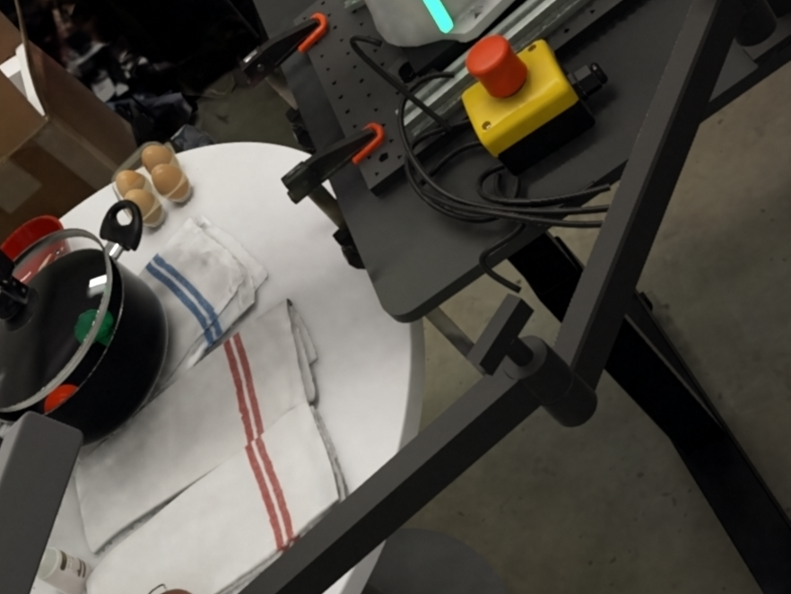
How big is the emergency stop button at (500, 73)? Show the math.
Physical span ~ 4.8 cm
Opposite edges: (478, 43), (514, 91)
Apparent span = sqrt((514 - 478)**2 + (91 - 43)**2) = 60 px
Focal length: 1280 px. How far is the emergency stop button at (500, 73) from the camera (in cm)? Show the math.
Depth = focal length * physical span / apparent span = 1280 * 4.8 / 60 = 102.4 cm
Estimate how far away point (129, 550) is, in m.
1.421
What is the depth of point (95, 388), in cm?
146.7
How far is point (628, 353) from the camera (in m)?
1.561
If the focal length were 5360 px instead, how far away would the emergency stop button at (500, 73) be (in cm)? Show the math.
Depth = focal length * physical span / apparent span = 5360 * 4.8 / 60 = 428.8 cm
